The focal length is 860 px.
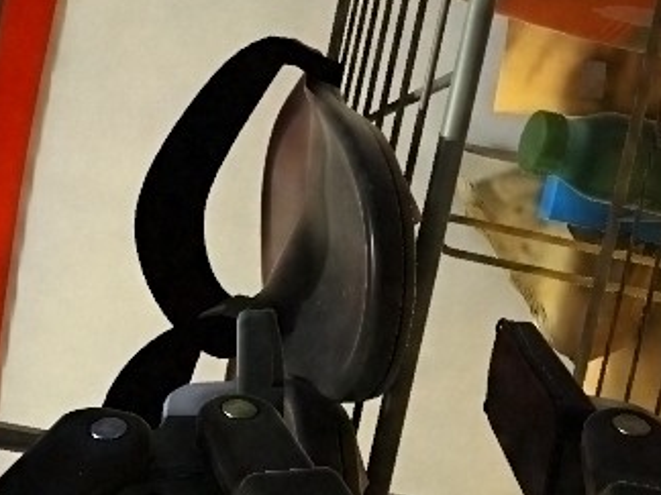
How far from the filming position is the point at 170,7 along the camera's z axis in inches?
35.88

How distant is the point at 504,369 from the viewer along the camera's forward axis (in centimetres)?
16.6

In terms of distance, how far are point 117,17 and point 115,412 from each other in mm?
853

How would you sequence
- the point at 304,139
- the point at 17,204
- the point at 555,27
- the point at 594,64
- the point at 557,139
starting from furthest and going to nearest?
the point at 17,204 → the point at 594,64 → the point at 557,139 → the point at 555,27 → the point at 304,139

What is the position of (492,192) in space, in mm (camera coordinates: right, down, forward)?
(166, -56, 911)

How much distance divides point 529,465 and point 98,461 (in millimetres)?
77

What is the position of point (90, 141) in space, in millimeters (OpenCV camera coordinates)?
(-258, -115, 908)

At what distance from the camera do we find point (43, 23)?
0.882m

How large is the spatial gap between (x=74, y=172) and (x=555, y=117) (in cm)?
49.0

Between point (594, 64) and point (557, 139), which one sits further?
point (594, 64)

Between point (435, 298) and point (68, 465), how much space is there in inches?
35.26

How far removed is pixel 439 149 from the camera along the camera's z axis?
0.805 ft

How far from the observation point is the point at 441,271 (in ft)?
3.235

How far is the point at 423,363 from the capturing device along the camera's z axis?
99.1 cm

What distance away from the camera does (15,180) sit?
89.0cm

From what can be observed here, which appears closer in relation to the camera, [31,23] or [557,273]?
[557,273]

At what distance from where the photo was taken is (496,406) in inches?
6.67
